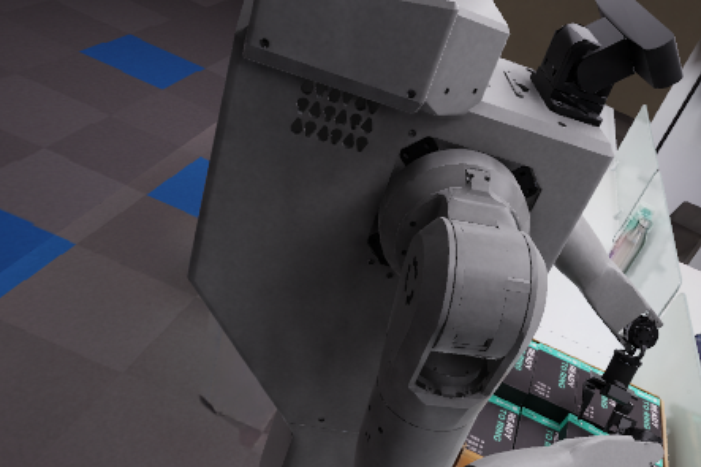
- What gripper opening do I need for the box located at (556, 393) in m?
- 0.11 m
